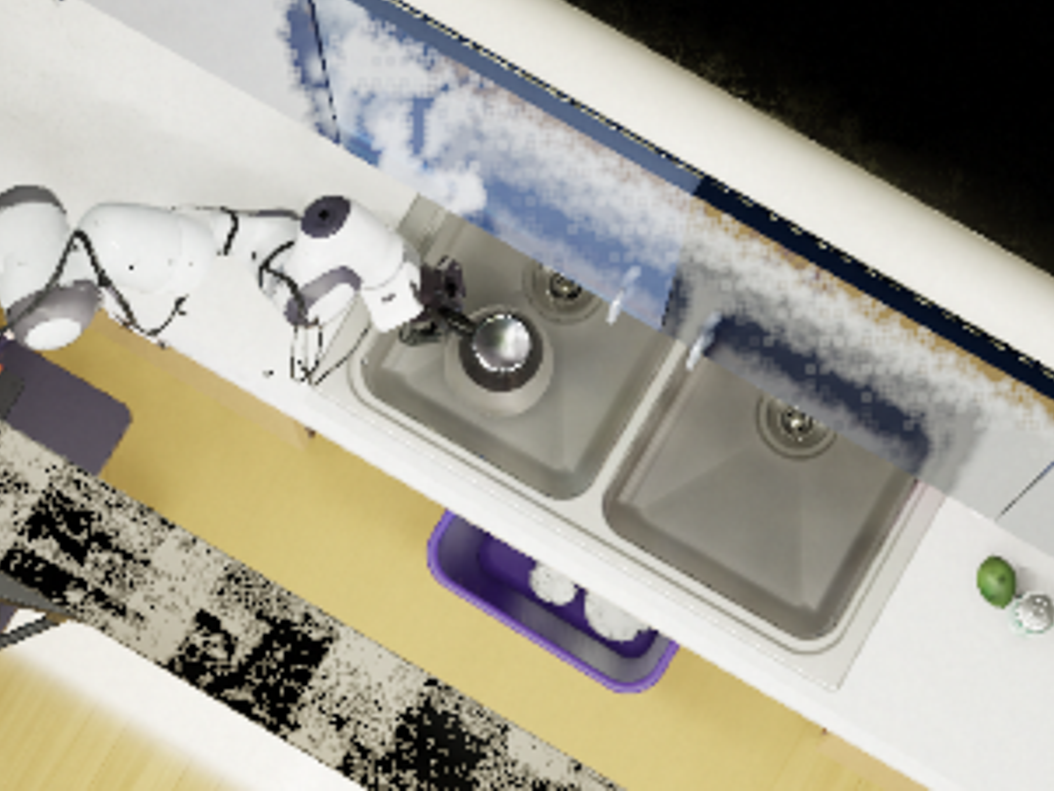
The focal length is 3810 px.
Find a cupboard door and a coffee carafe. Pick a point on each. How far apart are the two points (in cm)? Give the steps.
Cupboard door: pixel (985, 428), depth: about 409.8 cm
Coffee carafe: pixel (467, 379), depth: about 519.9 cm
Difference in the image plane: about 59.2 cm
Depth difference = 519.9 - 409.8 = 110.1 cm
Total distance = sqrt(difference in the image plane^2 + depth difference^2) = sqrt(59.2^2 + 110.1^2) = 125.0 cm
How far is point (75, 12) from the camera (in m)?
5.30
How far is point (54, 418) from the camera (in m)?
5.20
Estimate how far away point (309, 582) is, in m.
5.98
